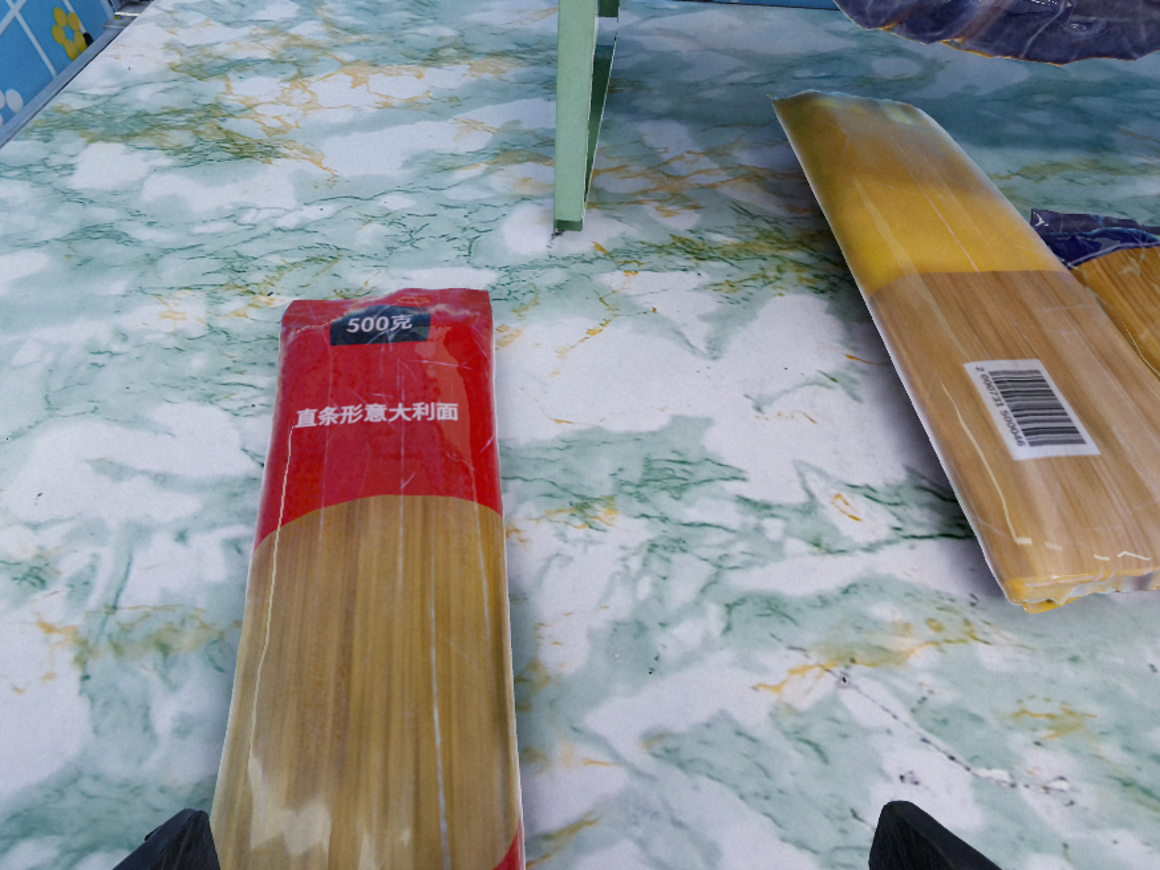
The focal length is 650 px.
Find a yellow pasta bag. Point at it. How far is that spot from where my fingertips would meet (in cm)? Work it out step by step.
Where the fingertips would meet: at (541, 848), depth ≈ 8.9 cm
Yellow pasta bag: at (982, 330), depth ≈ 22.6 cm
Forward = object depth - fingertip depth = 22.6 - 8.9 = 13.7 cm
Right of the fingertips ≈ 16.0 cm
Down from the fingertips ≈ -9.5 cm
Total distance = sqrt(forward^2 + right^2 + down^2) = sqrt(13.7^2 + 16.0^2 + (-9.5)^2) = 23.1 cm
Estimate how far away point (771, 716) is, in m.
0.19
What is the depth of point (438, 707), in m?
0.17
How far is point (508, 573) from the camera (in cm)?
21.9
